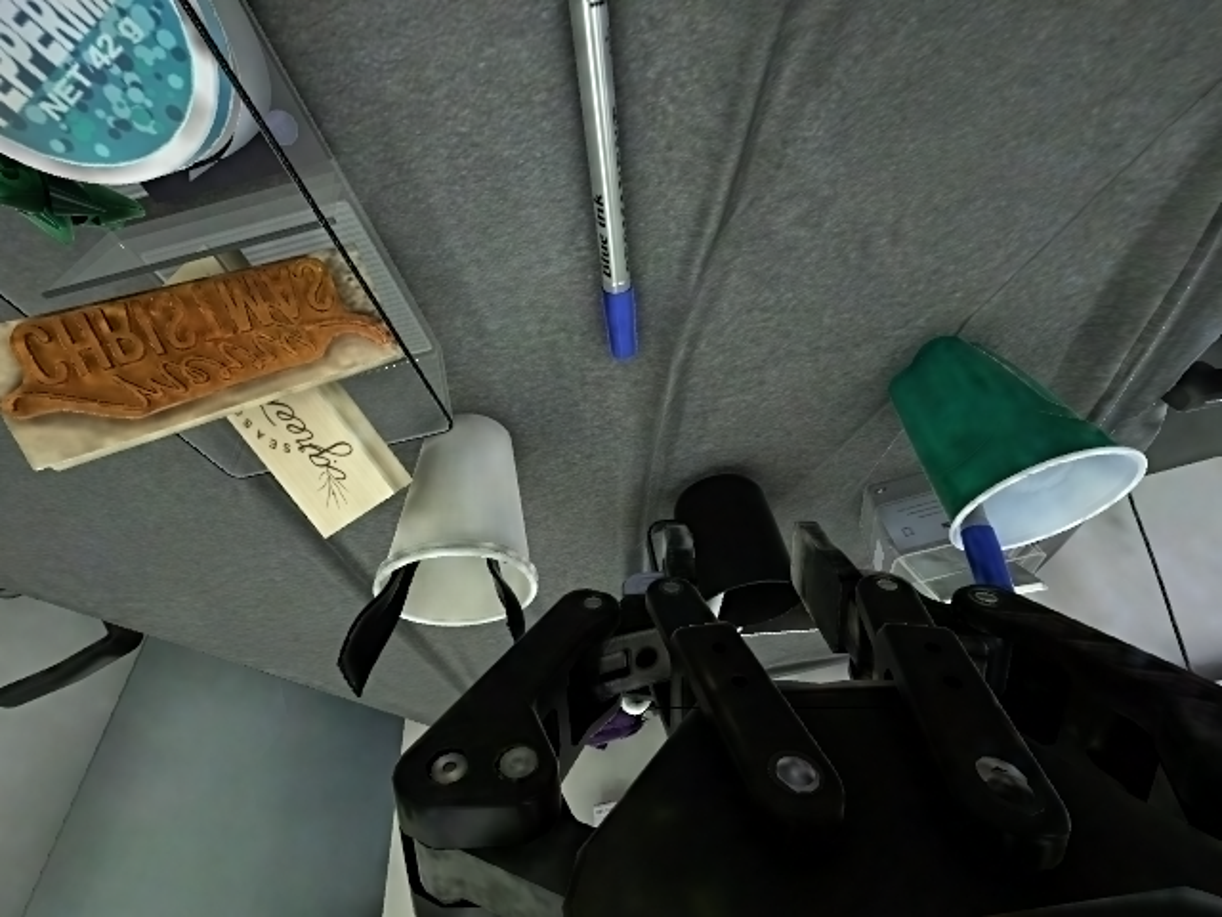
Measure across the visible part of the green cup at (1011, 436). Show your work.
Actual size ≈ 9.6 cm
Opposite edges: (950, 523), (1045, 388)
Size in pixels = √((1045 − 950)² + (523 − 388)²) = 165 px
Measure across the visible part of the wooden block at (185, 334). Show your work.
Actual size ≈ 5.4 cm
Opposite edges: (169, 284), (213, 420)
Size in pixels = √((213 − 169)² + (420 − 284)²) = 143 px
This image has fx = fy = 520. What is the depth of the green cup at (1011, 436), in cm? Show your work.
Distance = focal length × actual size ÷ size in pixels = 520 × 9.6 ÷ 165 = 30.3 cm
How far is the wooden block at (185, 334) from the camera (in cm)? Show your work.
Distance = focal length × actual size ÷ size in pixels = 520 × 5.4 ÷ 143 = 19.6 cm
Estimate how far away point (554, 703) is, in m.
0.10
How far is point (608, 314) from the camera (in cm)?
28.6
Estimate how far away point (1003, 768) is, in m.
0.07
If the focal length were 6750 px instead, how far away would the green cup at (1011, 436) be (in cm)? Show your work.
Distance = focal length × actual size ÷ size in pixels = 6750 × 9.6 ÷ 165 = 392.7 cm
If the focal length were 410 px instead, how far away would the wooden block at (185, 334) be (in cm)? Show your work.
Distance = focal length × actual size ÷ size in pixels = 410 × 5.4 ÷ 143 = 15.5 cm
